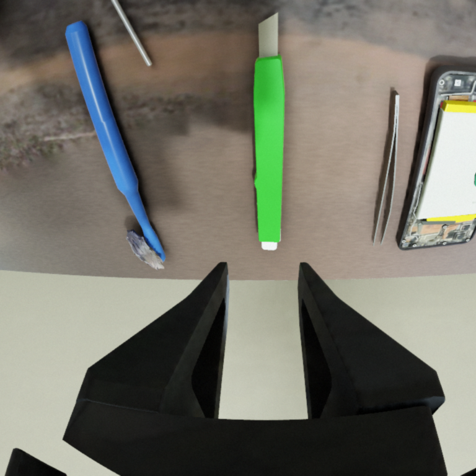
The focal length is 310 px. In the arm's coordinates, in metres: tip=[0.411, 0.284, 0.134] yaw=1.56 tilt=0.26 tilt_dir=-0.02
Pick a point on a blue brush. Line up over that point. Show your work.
Blue brush: at (81, 54)
Spot straight below the gripper: (264, 158)
Offset right in the picture: about -0.091 m
Offset up in the picture: about 0.075 m
Picture right, in the arm's axes = (cos(yaw), sin(yaw)) = (cos(1.56), sin(1.56)) = (0.011, 1.000)
Picture up, in the arm's axes = (-sin(yaw), cos(yaw)) = (-1.000, 0.011)
Move = offset right * picture right + offset up * picture up = -0.091 * (0.011, 1.000) + 0.075 * (-1.000, 0.011) = (-0.076, -0.090) m
Target = tip + move = (0.411, 0.284) + (-0.076, -0.090) = (0.335, 0.194) m
Length of the move = sqrt((-0.076)^2 + (-0.090)^2) = 0.118 m
Already lined up (within 0.02 m)? 0.118 >= 0.02, so no
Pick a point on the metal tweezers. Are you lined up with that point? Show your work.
Metal tweezers: at (393, 128)
Spot straight below the gripper: (264, 158)
Offset right in the picture: about 0.073 m
Offset up in the picture: about 0.025 m
Picture right, in the arm's axes = (cos(yaw), sin(yaw)) = (cos(1.56), sin(1.56)) = (0.011, 1.000)
Picture up, in the arm's axes = (-sin(yaw), cos(yaw)) = (-1.000, 0.011)
Move = offset right * picture right + offset up * picture up = 0.073 * (0.011, 1.000) + 0.025 * (-1.000, 0.011) = (-0.024, 0.073) m
Target = tip + move = (0.411, 0.284) + (-0.024, 0.073) = (0.387, 0.357) m
Length of the move = sqrt((-0.024)^2 + 0.073^2) = 0.077 m
Lined up (within 0.02 m)? 0.077 >= 0.02, so no
